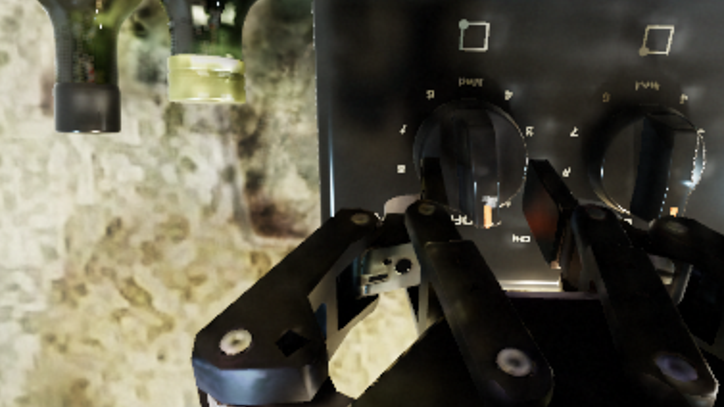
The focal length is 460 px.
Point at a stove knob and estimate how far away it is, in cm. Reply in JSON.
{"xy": [667, 164], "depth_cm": 17.3}
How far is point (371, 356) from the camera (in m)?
0.304
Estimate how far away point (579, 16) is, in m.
0.180
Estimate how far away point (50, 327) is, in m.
0.303
